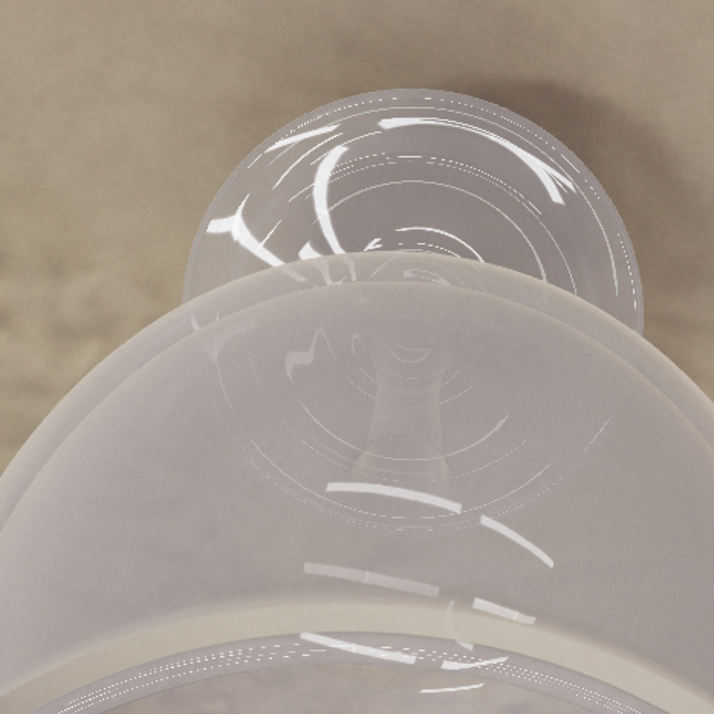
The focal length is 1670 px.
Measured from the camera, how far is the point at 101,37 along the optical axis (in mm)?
274

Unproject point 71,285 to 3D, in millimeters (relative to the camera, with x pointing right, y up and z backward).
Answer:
(-48, 12, -284)

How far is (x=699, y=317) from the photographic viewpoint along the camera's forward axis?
11.00 inches

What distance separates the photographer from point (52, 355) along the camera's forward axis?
0.287m

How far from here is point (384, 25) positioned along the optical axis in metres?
0.271

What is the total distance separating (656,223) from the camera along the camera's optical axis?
0.906ft

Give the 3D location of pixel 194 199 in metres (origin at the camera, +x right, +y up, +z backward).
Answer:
(-0.026, 0.026, -0.279)

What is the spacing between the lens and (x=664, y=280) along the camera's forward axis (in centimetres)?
27.8

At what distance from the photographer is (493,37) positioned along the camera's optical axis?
0.270 metres

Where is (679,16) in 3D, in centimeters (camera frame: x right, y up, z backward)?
(5.1, 5.4, -26.8)

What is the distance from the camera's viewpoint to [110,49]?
27.4 cm

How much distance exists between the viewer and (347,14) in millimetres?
271
